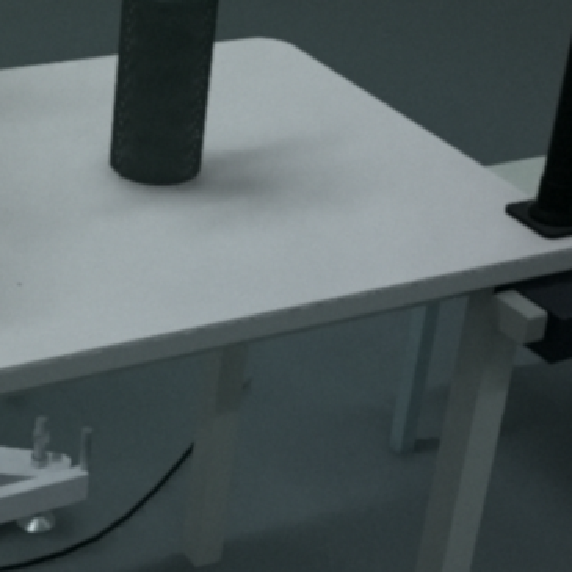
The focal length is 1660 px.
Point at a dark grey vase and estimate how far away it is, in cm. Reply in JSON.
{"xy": [157, 7], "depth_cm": 157.2}
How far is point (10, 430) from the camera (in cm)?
258.7
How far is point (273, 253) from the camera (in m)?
1.545
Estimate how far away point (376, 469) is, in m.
2.555
